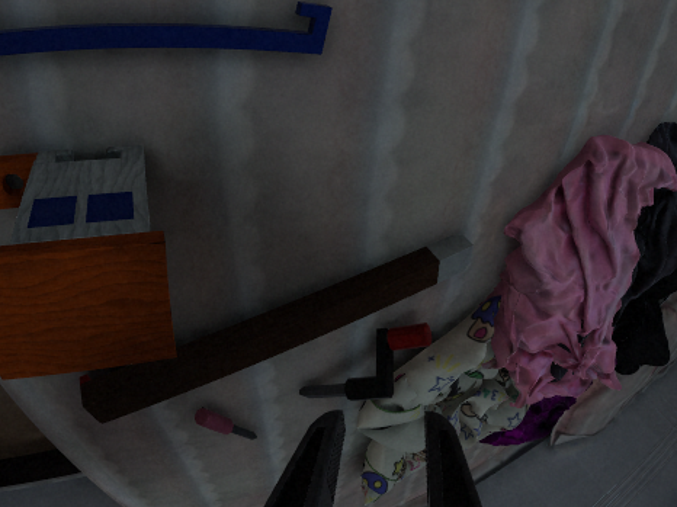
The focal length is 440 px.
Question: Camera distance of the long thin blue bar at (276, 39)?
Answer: 15.4 cm

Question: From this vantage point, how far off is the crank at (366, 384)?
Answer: 30.1 cm

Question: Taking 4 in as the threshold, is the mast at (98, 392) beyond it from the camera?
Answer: Yes

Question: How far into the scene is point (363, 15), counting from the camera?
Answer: 16.7 cm

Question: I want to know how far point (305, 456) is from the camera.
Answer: 11.1 cm

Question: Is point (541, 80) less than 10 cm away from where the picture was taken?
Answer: No

